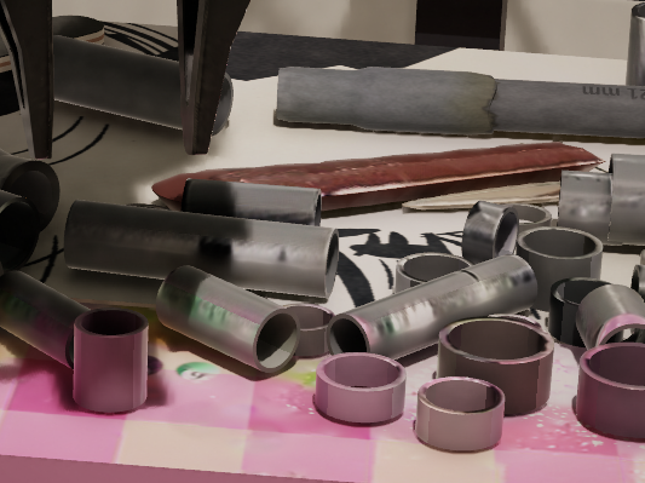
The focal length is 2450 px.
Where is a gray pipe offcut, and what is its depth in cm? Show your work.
Location: (216, 308)
Edges: (160, 287), (296, 349)
Size in the image = sqrt((296 - 160)^2 + (349 - 287)^2) = 149 px
True size ≈ 4.9 cm
Depth = focal length * true size / size in the image = 2450 * 4.9 / 149 = 80.6 cm
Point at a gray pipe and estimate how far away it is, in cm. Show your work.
Location: (203, 241)
Edges: (64, 233), (337, 263)
Size in the image = sqrt((337 - 64)^2 + (263 - 233)^2) = 275 px
True size ≈ 9.4 cm
Depth = focal length * true size / size in the image = 2450 * 9.4 / 275 = 83.7 cm
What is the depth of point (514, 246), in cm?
86.3
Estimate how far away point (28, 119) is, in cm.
71.5
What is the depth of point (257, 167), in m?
0.91
